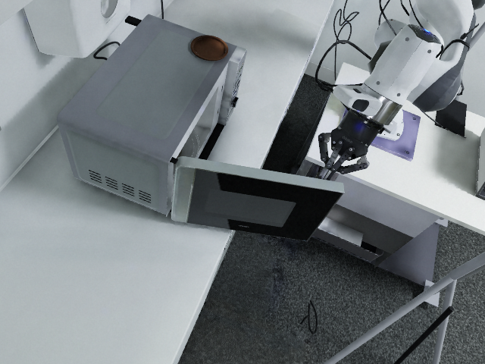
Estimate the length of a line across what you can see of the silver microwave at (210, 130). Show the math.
Real size ~ 48.4 cm
Opposite edges: (172, 219), (245, 49)
Size in the image = sqrt((245 - 172)**2 + (219 - 49)**2) = 185 px
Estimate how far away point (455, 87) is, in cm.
78.5
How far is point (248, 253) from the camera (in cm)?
200.6
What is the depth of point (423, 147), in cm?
158.7
